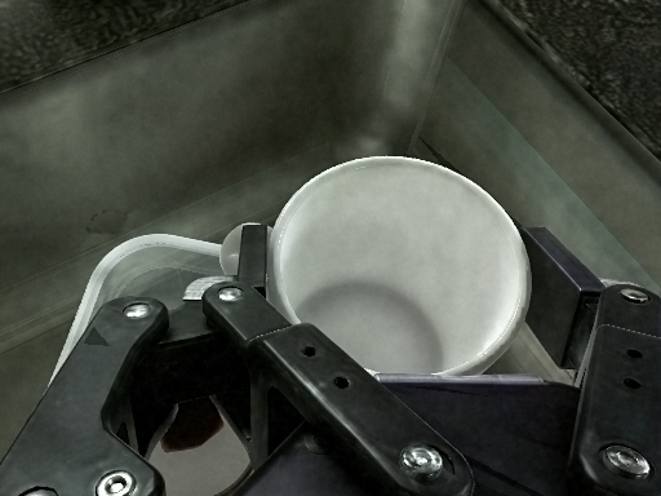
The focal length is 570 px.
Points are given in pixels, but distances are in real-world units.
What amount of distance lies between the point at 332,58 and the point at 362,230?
142 mm

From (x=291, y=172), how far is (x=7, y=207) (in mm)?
168

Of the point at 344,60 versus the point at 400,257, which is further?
the point at 344,60

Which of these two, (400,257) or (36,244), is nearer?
(400,257)

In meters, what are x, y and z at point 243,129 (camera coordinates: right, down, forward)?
(-0.048, -0.063, 0.309)

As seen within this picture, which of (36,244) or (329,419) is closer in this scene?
(329,419)

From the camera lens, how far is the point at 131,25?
232mm

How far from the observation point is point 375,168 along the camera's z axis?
0.555ft

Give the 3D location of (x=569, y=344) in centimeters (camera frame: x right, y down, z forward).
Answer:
(5.4, 2.2, 13.7)

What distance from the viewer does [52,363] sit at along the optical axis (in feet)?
0.994

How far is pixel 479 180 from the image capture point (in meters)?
0.313

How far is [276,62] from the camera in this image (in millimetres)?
285

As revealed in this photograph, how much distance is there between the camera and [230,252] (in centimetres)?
18.7

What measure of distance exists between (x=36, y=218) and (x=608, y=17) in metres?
0.271

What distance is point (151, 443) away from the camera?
108 millimetres

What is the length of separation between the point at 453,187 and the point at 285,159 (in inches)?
7.76

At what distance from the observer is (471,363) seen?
14.1 centimetres

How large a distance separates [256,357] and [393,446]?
30 millimetres

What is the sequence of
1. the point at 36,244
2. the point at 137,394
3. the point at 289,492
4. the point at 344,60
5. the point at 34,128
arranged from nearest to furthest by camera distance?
the point at 289,492, the point at 137,394, the point at 34,128, the point at 36,244, the point at 344,60

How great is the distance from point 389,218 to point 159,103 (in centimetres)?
13.3

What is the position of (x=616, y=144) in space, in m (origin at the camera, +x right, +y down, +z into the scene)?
(0.108, -0.039, 0.234)

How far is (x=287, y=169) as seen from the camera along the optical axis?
0.359 metres

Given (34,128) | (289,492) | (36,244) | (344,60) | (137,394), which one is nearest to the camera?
(289,492)
